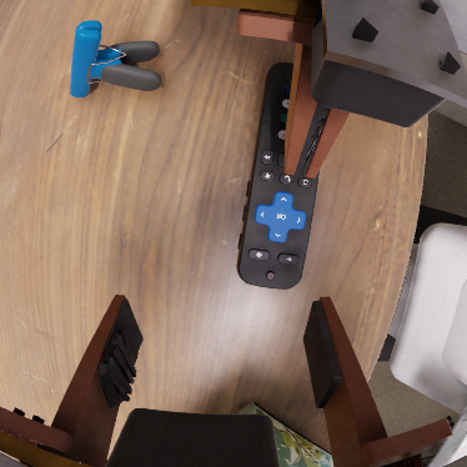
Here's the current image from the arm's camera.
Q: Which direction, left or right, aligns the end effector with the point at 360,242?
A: right
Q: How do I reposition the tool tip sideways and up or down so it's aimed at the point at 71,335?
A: left by 12.8 centimeters; down by 8.3 centimeters
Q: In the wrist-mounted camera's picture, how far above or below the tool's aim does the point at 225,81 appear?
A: up by 8.7 centimeters
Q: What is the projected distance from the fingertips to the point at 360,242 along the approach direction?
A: 7.2 centimeters
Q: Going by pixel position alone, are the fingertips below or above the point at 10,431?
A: above
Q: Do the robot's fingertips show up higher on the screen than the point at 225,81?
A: no
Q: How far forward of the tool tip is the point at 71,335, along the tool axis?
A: 4.3 centimeters
